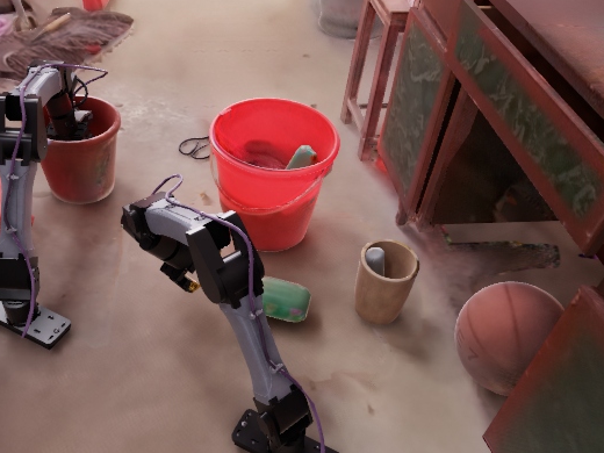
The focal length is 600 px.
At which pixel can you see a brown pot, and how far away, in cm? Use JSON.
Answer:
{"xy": [375, 306], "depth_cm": 130.6}

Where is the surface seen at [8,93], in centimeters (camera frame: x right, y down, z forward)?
(-57.9, -26.2, 116.9)

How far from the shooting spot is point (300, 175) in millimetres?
1293

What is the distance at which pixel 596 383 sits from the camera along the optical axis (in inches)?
29.58

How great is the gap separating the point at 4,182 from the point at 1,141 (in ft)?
0.267

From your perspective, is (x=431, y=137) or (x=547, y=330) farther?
(x=431, y=137)

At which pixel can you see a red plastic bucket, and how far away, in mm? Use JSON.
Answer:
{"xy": [275, 215], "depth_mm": 1377}

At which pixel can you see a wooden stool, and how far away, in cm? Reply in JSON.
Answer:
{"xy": [389, 5], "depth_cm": 151.7}

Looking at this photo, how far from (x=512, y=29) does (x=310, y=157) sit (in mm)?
572

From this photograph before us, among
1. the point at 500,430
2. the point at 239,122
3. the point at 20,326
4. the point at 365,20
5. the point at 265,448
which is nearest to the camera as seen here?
the point at 500,430

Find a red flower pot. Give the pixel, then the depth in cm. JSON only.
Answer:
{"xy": [76, 179], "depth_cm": 148.7}

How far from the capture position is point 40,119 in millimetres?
1171

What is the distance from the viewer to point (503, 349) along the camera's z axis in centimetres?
113.1

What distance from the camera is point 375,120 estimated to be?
1.725 m

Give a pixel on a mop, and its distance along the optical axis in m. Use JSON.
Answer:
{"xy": [51, 38], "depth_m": 2.079}

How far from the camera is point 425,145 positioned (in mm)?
1299

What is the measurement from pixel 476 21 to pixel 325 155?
1.786 feet

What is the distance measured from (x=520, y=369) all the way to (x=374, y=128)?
856mm

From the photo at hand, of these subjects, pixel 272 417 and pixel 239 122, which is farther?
pixel 239 122

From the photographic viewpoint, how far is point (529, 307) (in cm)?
114.6

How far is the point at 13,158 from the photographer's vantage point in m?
1.152

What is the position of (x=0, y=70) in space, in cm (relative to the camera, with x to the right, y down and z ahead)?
(-99.1, -51.3, 194.8)
